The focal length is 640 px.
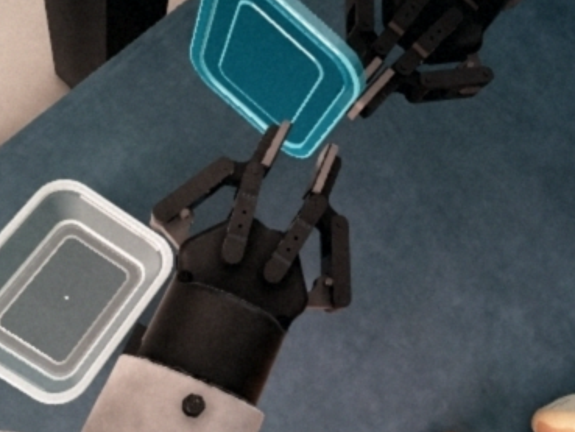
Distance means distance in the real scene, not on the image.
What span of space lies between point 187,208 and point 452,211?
1.150 feet

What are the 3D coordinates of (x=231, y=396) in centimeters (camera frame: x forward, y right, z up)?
(33.1, -2.8, -9.3)

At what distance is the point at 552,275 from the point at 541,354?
0.087 meters

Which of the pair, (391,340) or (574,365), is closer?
(391,340)

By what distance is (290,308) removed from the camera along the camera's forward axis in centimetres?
38.3

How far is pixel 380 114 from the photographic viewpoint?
662mm

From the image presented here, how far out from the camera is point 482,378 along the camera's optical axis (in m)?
0.609

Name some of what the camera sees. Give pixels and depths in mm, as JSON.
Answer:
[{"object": "clear plastic container", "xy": [63, 256], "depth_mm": 539}, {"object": "teal lid", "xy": [267, 47], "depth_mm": 412}]

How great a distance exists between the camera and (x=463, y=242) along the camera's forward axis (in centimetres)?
64.5

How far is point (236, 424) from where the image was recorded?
332 millimetres

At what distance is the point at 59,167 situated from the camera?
56.2 cm

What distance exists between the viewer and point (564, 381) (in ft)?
2.071

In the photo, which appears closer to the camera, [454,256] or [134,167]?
[134,167]

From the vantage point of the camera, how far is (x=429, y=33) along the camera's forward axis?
42.2cm

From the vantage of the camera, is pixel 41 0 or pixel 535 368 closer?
pixel 535 368

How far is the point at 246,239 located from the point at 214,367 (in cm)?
8.0

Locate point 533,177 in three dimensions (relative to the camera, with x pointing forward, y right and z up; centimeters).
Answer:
(69.2, 27.5, 4.4)

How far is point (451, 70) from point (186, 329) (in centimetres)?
24.2
